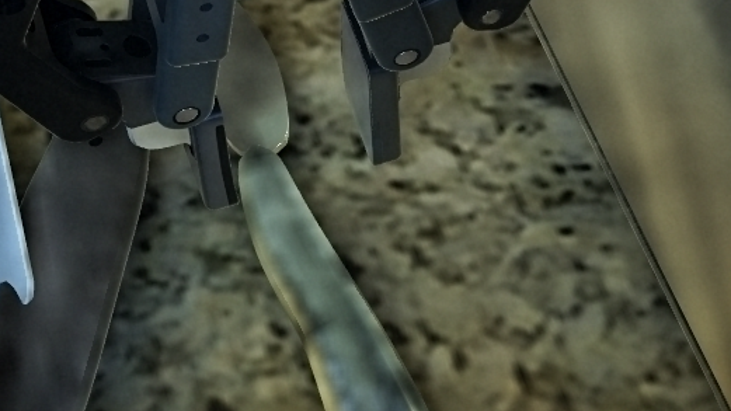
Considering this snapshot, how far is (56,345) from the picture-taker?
1.553 ft

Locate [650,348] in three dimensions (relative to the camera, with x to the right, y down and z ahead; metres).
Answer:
(0.064, 0.032, 0.500)

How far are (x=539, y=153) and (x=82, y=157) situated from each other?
4.27 inches

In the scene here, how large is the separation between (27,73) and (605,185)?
6.43 inches

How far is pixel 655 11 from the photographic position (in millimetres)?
453

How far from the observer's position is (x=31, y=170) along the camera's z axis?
1.747 feet

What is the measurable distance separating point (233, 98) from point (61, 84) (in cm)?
11.8

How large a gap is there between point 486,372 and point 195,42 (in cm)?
11.5

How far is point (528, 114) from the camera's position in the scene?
1.790 feet

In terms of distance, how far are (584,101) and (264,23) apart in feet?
0.309

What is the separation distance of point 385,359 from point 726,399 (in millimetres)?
74

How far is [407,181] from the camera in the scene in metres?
0.531

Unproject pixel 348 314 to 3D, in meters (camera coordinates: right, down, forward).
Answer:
(-0.004, 0.024, 0.495)

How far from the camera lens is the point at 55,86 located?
1.400 feet

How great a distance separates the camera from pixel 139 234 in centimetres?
52.0

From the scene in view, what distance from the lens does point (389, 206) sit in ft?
1.726

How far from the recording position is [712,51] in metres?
0.427

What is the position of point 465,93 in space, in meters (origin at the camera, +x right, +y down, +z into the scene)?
(0.024, -0.028, 0.550)
